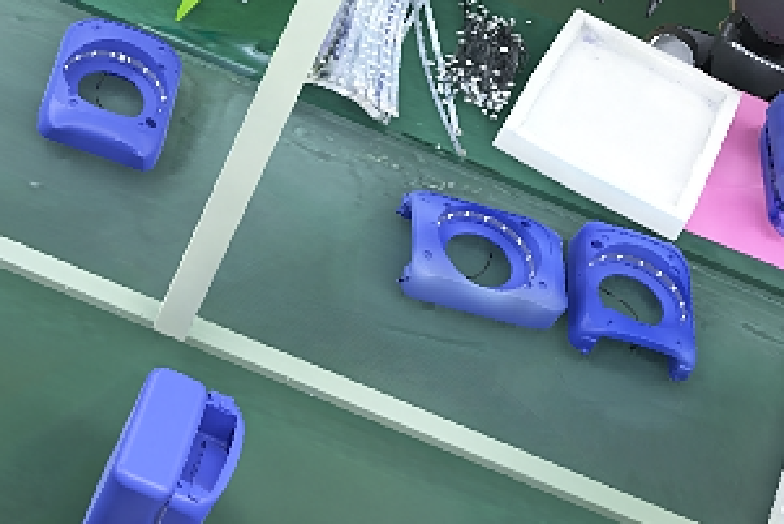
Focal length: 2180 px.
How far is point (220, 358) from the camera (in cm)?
272.2
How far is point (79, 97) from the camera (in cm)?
290.1
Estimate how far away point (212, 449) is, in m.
2.375
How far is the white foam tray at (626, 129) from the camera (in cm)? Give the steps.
Physical size ≈ 29.0 cm
Edges: (531, 76), (710, 168)
Apparent size = √((710 - 531)² + (168 - 76)²) = 201 px
Distance from the camera = focal length · physical size / apparent size = 2180 · 29.0 / 201 = 314.5 cm
